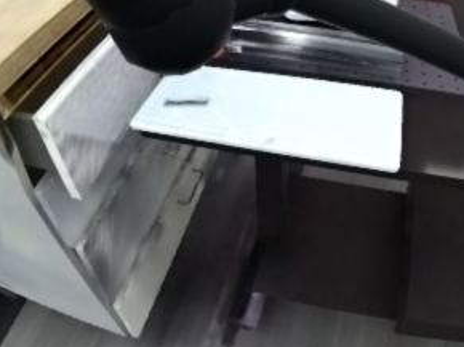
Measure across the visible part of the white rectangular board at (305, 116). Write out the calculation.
Physical size ≈ 33.6 cm
Edges: (152, 92), (401, 132)
Size in the image = √((401 − 152)² + (132 − 92)²) = 252 px
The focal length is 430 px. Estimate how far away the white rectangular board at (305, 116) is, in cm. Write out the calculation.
Distance from the camera = focal length × physical size / size in the image = 430 × 33.6 / 252 = 57.3 cm
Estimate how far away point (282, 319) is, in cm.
102.2
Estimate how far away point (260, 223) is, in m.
1.04
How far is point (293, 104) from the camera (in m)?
0.54
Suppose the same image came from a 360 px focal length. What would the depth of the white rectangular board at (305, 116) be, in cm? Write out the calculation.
Distance from the camera = focal length × physical size / size in the image = 360 × 33.6 / 252 = 48.0 cm
